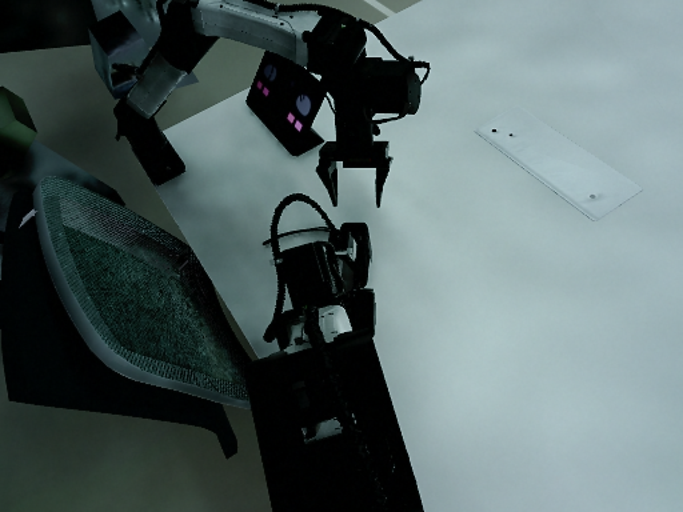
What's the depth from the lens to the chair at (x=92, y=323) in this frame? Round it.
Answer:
66 cm
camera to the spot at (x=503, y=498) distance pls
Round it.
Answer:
69 cm
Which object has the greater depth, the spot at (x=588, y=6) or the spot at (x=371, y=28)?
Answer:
the spot at (x=588, y=6)
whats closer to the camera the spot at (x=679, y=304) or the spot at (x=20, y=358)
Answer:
the spot at (x=20, y=358)
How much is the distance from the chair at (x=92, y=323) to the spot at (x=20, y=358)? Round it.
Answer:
9 cm
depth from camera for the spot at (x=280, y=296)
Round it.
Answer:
65 cm
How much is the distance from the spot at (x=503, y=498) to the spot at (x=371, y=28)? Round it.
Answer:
65 cm
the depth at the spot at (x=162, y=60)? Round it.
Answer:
90 cm
